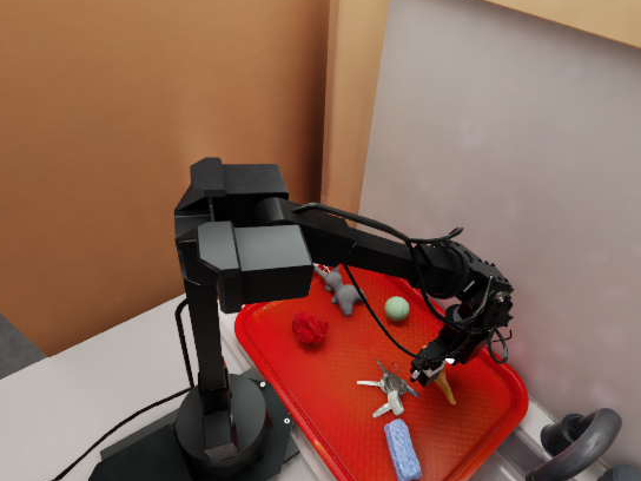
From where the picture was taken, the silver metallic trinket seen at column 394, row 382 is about 52.7 centimetres away.
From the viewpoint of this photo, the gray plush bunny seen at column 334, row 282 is 64.3 centimetres away.
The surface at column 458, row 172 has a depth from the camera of 49.3 centimetres.
